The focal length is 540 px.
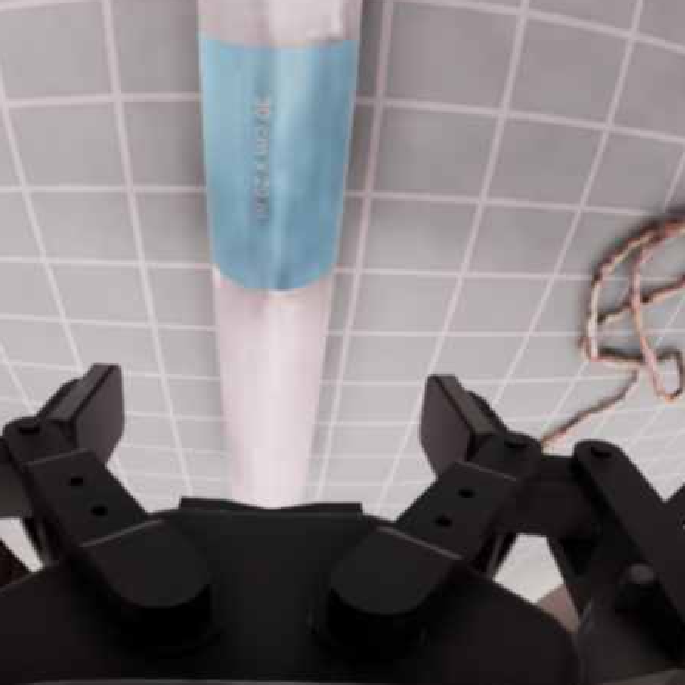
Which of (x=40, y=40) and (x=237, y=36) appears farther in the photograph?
(x=40, y=40)

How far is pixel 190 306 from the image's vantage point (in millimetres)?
241

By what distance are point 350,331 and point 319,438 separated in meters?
0.095

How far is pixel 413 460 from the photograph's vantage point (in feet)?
1.169

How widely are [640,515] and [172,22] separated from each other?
18.4 cm

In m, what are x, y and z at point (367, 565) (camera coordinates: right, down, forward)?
(0.004, 0.028, 0.064)

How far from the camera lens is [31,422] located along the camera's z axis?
0.097 metres

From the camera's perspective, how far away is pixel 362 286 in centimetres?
23.9

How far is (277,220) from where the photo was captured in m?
0.155

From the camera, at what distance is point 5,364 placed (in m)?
0.267

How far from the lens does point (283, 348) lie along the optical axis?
198 mm

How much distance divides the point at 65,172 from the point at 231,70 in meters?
0.101

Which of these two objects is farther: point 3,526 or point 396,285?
point 3,526

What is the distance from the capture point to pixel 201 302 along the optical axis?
0.787 feet

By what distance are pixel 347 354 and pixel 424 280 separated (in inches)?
2.29

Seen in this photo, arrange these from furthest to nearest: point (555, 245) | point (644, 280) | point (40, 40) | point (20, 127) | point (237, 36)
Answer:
point (644, 280) > point (555, 245) > point (20, 127) > point (40, 40) > point (237, 36)

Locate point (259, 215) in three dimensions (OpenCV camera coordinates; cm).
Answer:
(-2.4, -3.7, 15.4)
